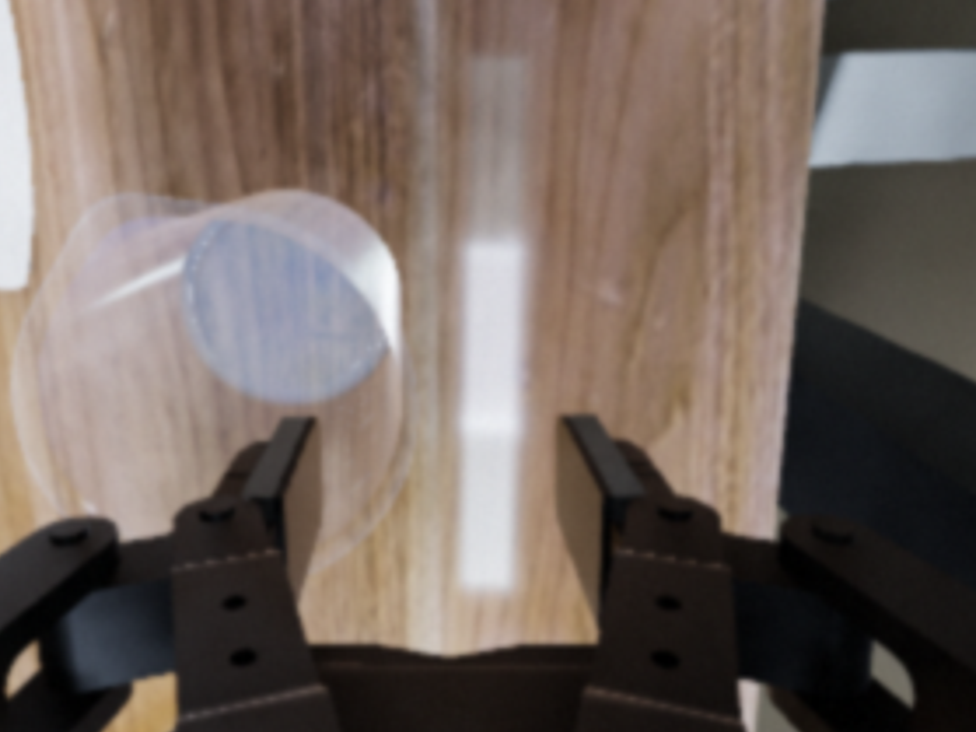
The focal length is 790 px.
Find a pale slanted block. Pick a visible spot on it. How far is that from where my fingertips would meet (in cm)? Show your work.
Where the fingertips would meet: at (438, 473), depth ≈ 14.9 cm
Pale slanted block: at (974, 89), depth ≈ 75.1 cm
Forward = object depth − fingertip depth = 75.1 − 14.9 = 60.2 cm
Right of the fingertips ≈ 54.7 cm
Down from the fingertips ≈ -22.9 cm
Total distance = √(forward² + right² + down²) = √(60.2² + 54.7² + (-22.9)²) = 84.5 cm
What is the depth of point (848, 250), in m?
1.10
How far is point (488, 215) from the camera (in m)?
0.23
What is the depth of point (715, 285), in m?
0.24
